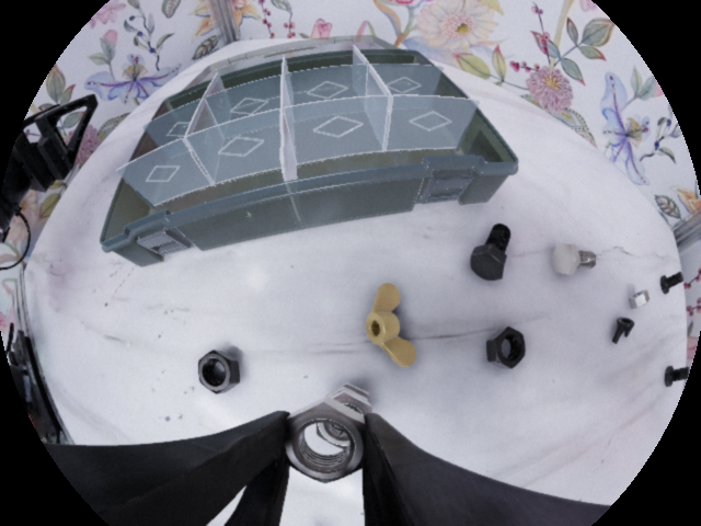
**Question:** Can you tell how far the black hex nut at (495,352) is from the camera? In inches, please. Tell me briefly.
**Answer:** The camera sees the black hex nut at (495,352) at a depth of 4.7 in.

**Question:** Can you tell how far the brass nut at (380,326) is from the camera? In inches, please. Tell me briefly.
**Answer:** The camera sees the brass nut at (380,326) at a depth of 4.8 in.

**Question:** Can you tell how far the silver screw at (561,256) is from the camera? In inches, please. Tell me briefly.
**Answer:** The camera sees the silver screw at (561,256) at a depth of 5.6 in.

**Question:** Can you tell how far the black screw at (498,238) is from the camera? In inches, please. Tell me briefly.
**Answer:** The camera sees the black screw at (498,238) at a depth of 5.6 in.

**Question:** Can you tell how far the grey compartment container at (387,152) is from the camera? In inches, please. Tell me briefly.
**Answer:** The camera sees the grey compartment container at (387,152) at a depth of 7.4 in.

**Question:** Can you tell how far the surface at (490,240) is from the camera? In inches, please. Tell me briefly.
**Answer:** The camera sees the surface at (490,240) at a depth of 5.7 in.

